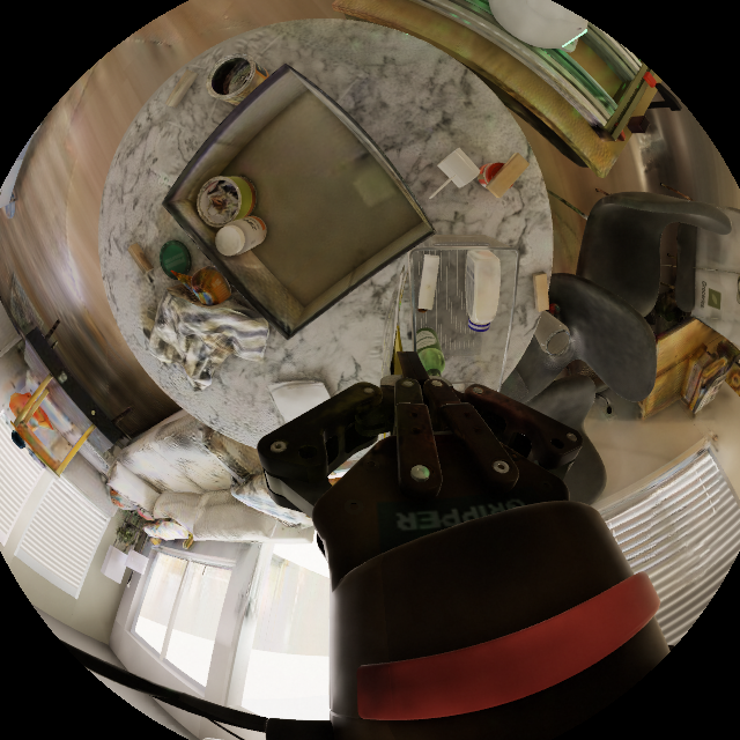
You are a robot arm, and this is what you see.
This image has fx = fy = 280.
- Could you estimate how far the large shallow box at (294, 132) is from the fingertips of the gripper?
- Around 42.9 cm
